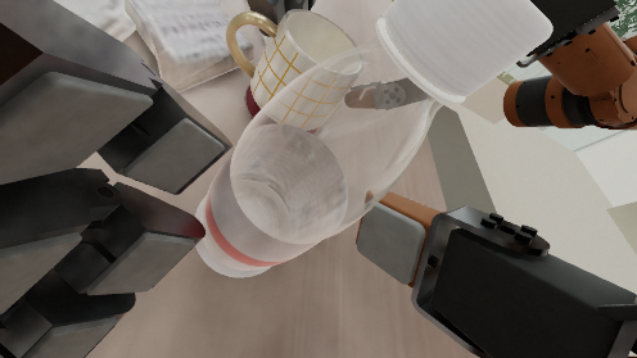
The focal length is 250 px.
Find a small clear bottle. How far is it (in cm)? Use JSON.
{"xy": [248, 223], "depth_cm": 9.5}
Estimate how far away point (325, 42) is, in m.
0.260
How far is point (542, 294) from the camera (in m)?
0.061
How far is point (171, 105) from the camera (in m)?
0.082
